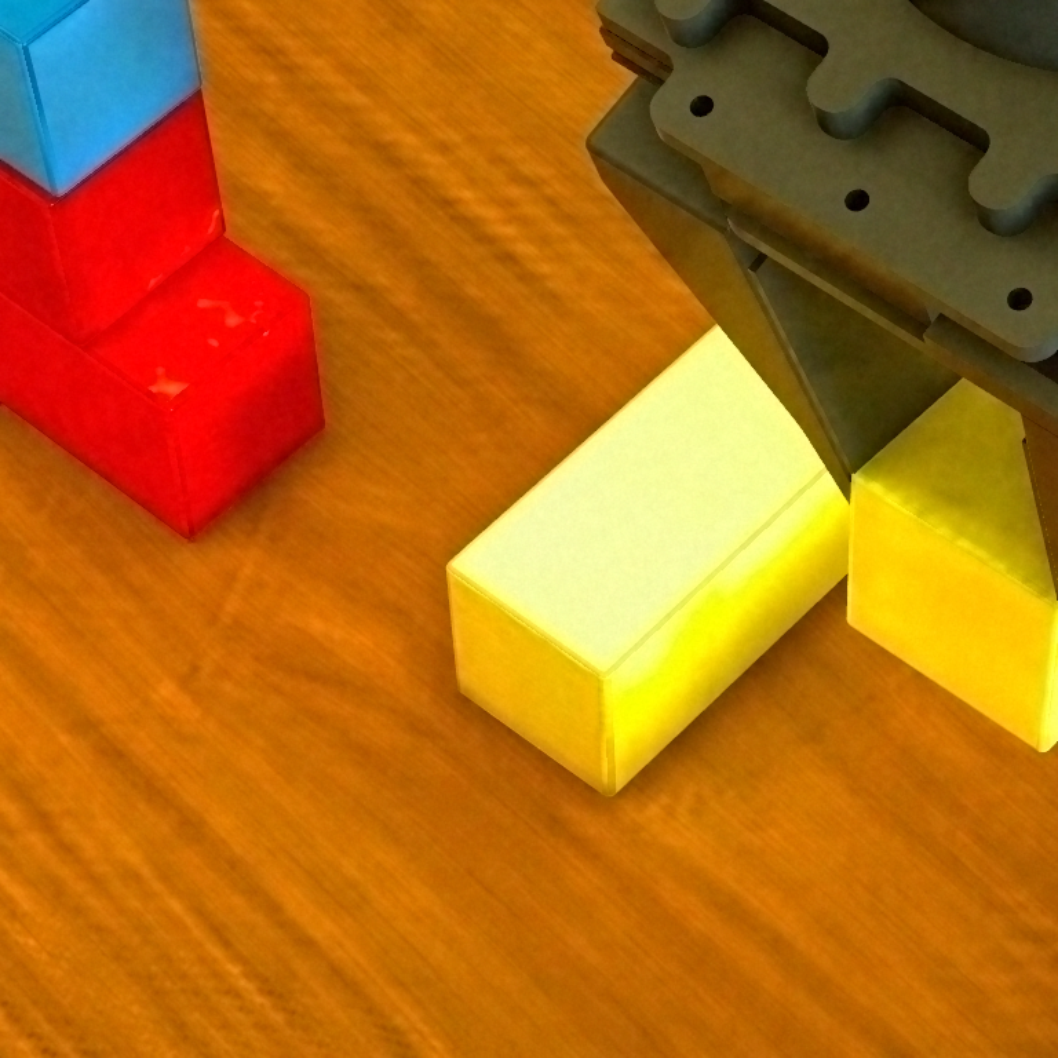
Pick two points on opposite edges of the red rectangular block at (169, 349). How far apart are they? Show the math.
Actual span ≈ 4.1 cm
Endpoints: (85, 465), (244, 249)
Apparent span = √((244 − 85)² + (465 − 249)²) = 268 px
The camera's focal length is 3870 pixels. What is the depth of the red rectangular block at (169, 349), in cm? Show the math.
Distance = focal length × actual span ÷ apparent span = 3870 × 4.1 ÷ 268 = 59.2 cm
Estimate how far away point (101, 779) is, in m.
0.534
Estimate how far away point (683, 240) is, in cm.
41.5
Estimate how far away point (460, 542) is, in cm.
55.7
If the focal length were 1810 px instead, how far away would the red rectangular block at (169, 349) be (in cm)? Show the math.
Distance = focal length × actual span ÷ apparent span = 1810 × 4.1 ÷ 268 = 27.7 cm
